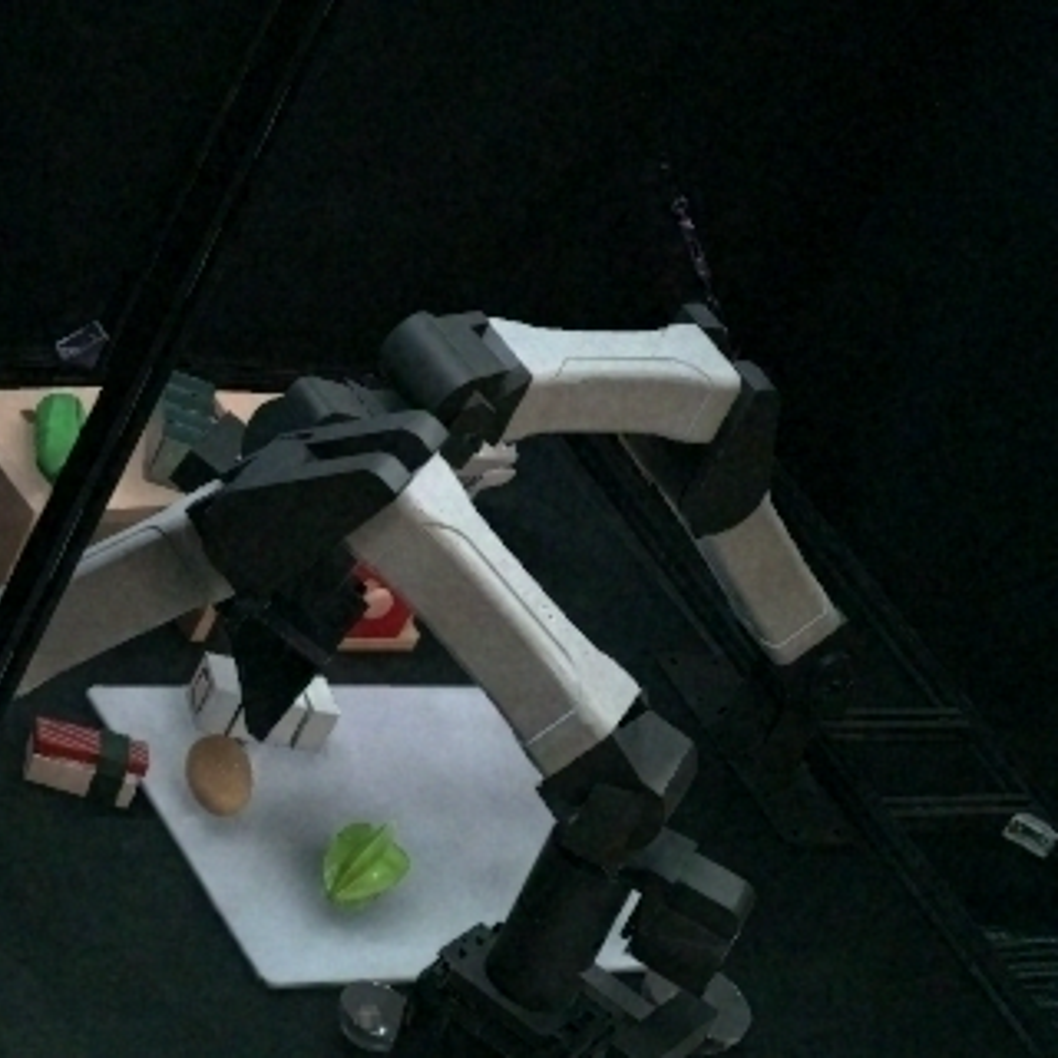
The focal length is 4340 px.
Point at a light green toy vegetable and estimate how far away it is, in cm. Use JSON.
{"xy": [375, 861], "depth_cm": 275.7}
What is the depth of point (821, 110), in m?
3.345
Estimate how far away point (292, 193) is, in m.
3.147
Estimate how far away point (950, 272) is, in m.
3.301
